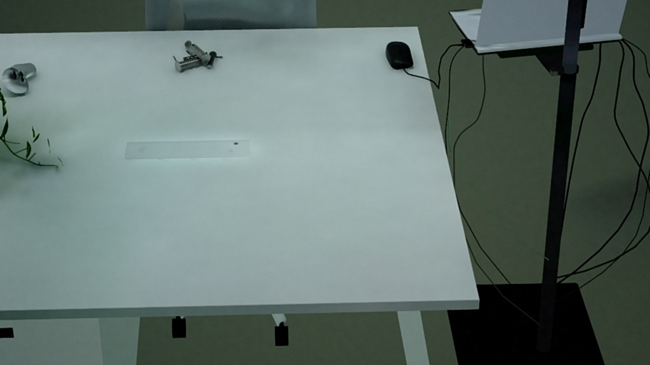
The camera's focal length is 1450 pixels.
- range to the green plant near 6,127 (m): 3.30
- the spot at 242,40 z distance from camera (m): 3.86
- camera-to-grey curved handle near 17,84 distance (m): 3.60
